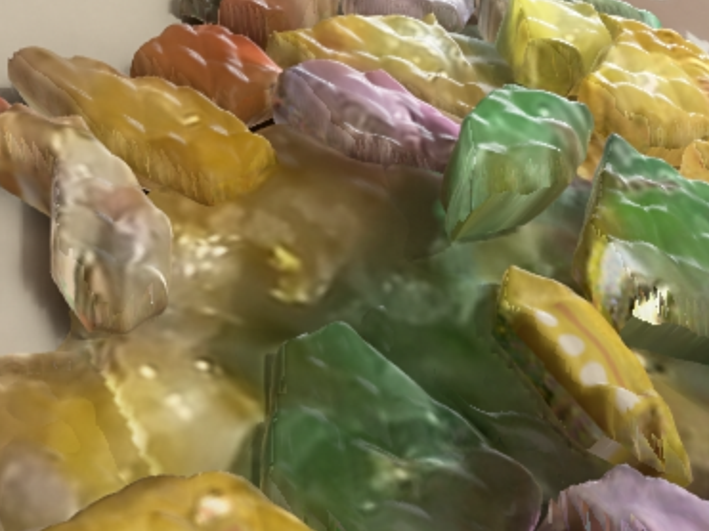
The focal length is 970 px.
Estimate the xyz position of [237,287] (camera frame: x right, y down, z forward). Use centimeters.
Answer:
(-1.5, 0.3, 12.5)

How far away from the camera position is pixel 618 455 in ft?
0.394

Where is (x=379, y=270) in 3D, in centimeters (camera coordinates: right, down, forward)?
(0.3, 0.1, 13.2)

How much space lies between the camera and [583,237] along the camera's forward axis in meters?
0.134

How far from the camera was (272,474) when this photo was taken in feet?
0.339

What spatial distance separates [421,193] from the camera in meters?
0.142

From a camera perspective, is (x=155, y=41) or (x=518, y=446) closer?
(x=518, y=446)

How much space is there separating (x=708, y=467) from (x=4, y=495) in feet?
0.275

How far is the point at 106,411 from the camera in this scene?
108 mm

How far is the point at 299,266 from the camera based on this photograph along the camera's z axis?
0.424 feet

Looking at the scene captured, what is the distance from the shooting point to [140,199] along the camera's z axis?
0.121 meters

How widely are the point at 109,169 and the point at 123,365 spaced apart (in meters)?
0.028

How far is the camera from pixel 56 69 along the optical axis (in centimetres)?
13.4

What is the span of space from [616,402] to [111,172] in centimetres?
6.8

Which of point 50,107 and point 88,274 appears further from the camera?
point 50,107

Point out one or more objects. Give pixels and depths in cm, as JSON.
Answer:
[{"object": "pink wrapped candy", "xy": [312, 86], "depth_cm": 14.6}, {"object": "yellow wrapped sweet", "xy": [322, 245], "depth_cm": 13.2}, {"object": "cream wrapped candy", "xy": [94, 184], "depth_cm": 12.0}, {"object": "green wrapped sweet", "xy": [528, 142], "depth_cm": 13.0}]

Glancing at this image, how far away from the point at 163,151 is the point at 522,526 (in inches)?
2.61
